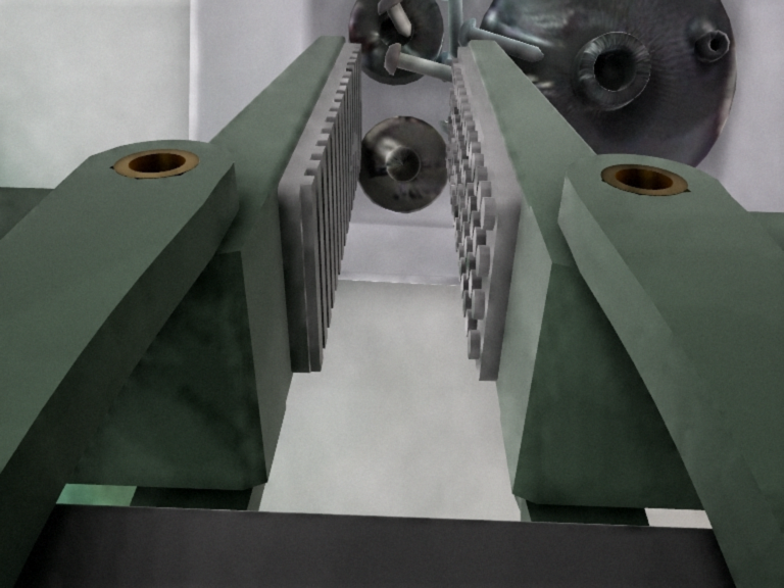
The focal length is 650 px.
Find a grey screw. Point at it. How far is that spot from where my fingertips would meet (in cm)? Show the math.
Where the fingertips would meet: pixel (405, 109), depth ≈ 11.8 cm
Grey screw: pixel (441, 70), depth ≈ 11.9 cm
Ahead = object depth − fingertip depth = 11.9 − 11.8 = 0.1 cm
Right of the fingertips ≈ 0.7 cm
Down from the fingertips ≈ -0.7 cm
Distance = √(ahead² + right² + down²) = √(0.1² + 0.7² + (-0.7)²) = 1.0 cm
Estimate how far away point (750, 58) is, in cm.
12.3
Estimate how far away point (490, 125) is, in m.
0.075
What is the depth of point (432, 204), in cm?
13.2
